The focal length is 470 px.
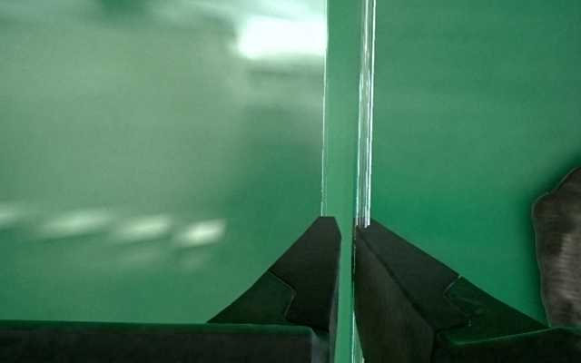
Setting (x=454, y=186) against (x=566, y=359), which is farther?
(x=454, y=186)

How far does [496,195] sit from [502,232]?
0.048 feet

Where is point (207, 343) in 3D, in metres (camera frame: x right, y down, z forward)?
(-0.005, 0.011, 0.031)

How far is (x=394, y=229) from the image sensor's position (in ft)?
0.616

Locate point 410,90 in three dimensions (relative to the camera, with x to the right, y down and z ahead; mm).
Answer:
(47, -36, 184)

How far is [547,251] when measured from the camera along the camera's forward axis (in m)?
0.173

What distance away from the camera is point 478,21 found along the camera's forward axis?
0.181m

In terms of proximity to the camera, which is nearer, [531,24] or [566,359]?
[566,359]

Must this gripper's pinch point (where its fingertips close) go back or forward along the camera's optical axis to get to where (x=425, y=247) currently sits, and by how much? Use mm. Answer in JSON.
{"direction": "forward", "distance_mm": 80}

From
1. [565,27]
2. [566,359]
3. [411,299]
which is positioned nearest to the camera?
[566,359]

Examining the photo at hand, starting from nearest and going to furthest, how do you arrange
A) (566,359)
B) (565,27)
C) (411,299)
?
(566,359) → (411,299) → (565,27)

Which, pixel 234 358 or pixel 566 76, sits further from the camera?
pixel 566 76

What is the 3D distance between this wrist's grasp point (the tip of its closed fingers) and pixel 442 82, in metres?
0.104

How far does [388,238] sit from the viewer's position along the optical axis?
88 millimetres

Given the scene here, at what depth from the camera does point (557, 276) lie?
0.565ft

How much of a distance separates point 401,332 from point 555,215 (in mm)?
132

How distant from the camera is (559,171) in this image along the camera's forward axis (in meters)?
0.182

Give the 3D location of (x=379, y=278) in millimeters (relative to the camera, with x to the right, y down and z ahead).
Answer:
(15, 16, 77)

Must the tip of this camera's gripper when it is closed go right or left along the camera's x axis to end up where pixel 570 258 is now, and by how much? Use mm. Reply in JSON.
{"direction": "right", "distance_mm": 89}

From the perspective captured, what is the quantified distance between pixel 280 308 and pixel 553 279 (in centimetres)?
15.0

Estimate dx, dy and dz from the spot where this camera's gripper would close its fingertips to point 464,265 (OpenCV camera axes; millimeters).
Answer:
(57, 19, 80)

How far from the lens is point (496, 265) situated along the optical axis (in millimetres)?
185

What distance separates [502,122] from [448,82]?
26mm

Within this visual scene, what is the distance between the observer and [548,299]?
6.89 inches

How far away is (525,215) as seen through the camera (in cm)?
18.3

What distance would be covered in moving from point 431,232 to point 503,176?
35mm
